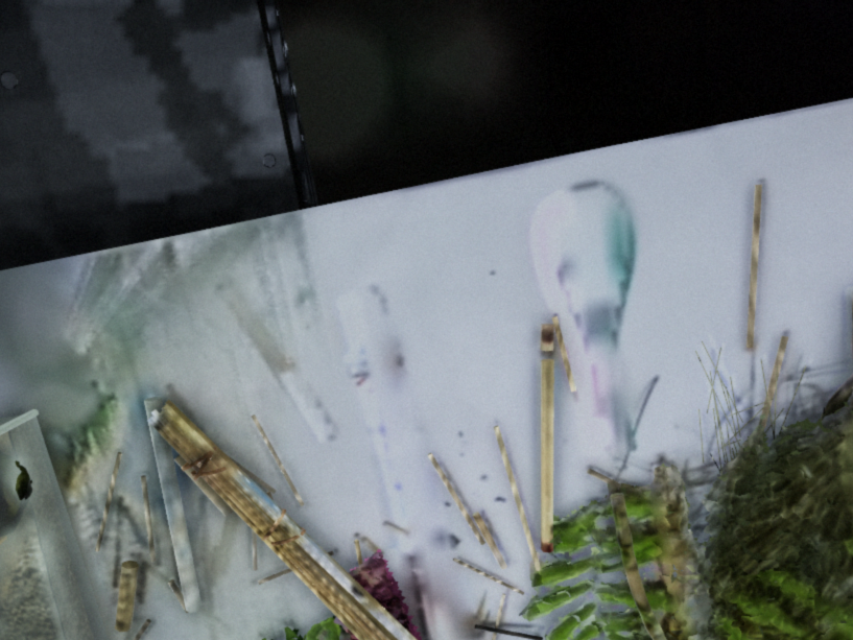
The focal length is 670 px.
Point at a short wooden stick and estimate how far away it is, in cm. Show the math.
Location: (127, 586)
Edge pixels: (123, 631), (130, 560)
Apparent size = sqrt((130 - 123)**2 + (631 - 560)**2) = 71 px
Physical size ~ 4.1 cm
Distance from the camera = focal length * physical size / apparent size = 670 * 4.1 / 71 = 38.7 cm
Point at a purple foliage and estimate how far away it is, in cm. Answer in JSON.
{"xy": [392, 600], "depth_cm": 36.6}
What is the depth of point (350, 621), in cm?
36.5
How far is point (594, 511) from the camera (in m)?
0.357
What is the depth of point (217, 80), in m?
0.490
